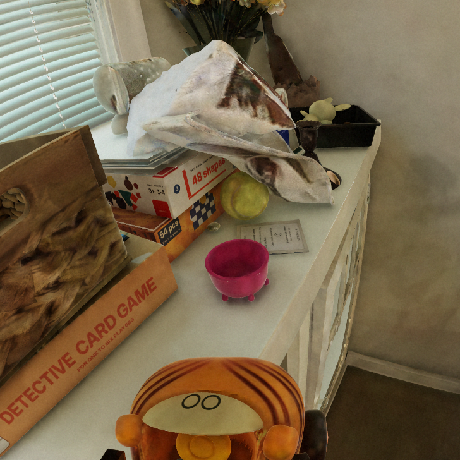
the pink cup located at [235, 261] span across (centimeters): 5.4
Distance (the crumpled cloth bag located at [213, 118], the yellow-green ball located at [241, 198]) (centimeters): 10.6
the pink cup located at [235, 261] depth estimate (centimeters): 31.9
